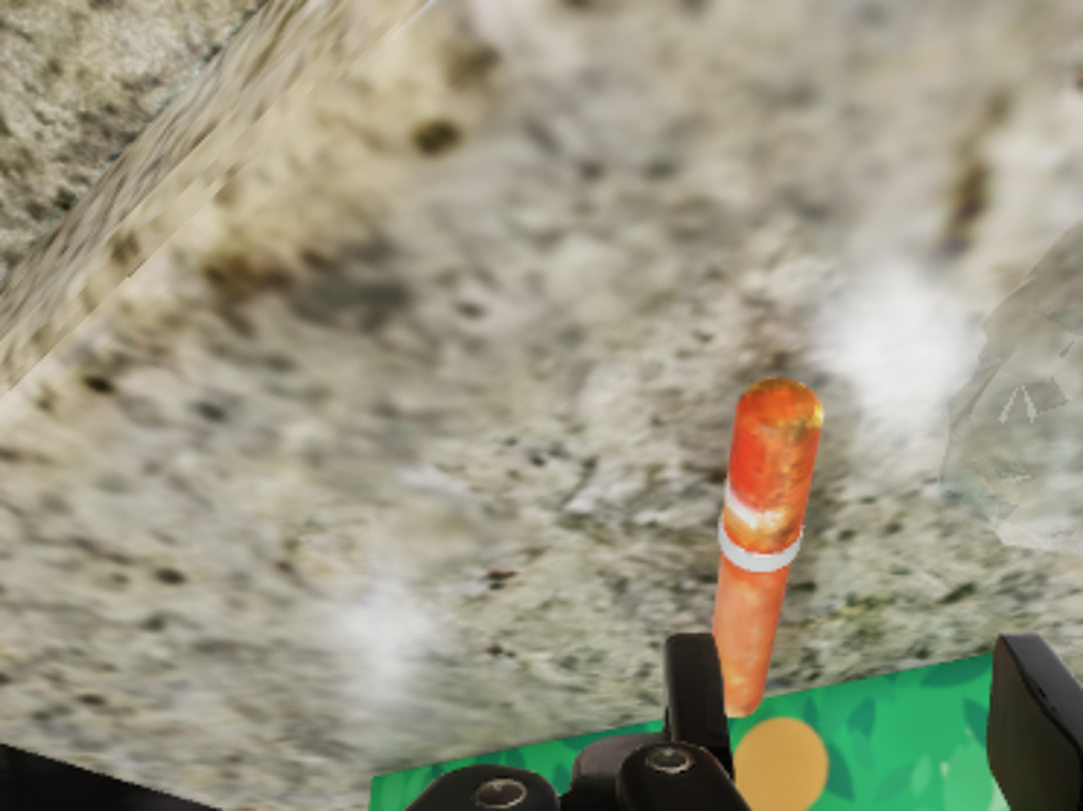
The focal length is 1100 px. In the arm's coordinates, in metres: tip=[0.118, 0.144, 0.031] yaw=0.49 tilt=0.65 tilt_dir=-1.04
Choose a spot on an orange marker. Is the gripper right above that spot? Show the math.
Orange marker: pixel (742, 631)
Where the gripper would land: (786, 313)
Error right in the picture ≈ -0.003 m
Error up in the picture ≈ -0.093 m
Picture right, in the arm's axes = (cos(yaw), sin(yaw)) = (cos(0.49), sin(0.49)) = (0.882, 0.471)
Picture up, in the arm's axes = (-sin(yaw), cos(yaw)) = (-0.471, 0.882)
Move = error right × picture right + error up × picture up = -0.003 × (0.882, 0.471) + (-0.093) × (-0.471, 0.882) = (0.041, -0.083) m
Target = tip + move = (0.118, 0.144) + (0.041, -0.083) = (0.159, 0.061) m
Length of the move = √(0.041² + (-0.083)²) = 0.093 m
Lined up (within 0.02 m)? 0.093 ≥ 0.02, so no
